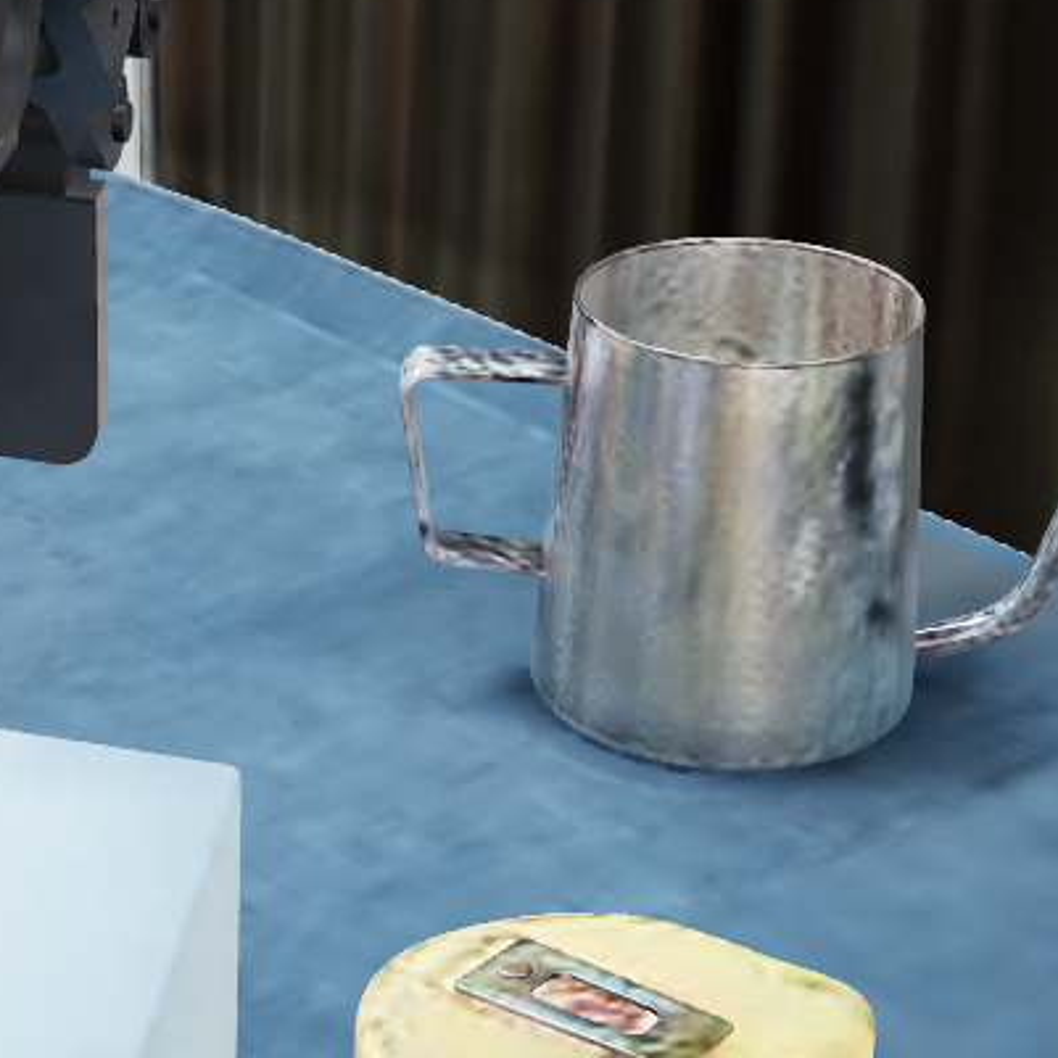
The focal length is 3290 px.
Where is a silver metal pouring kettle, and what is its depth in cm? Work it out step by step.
Position in the image: (674, 642)
Edges: (741, 769), (818, 245)
Apparent size = sqrt((818 - 741)^2 + (769 - 245)^2) = 530 px
True size ≈ 9.8 cm
Depth = focal length * true size / apparent size = 3290 * 9.8 / 530 = 60.8 cm
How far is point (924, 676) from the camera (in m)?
0.609
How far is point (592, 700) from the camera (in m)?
0.583
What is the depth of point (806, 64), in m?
0.758
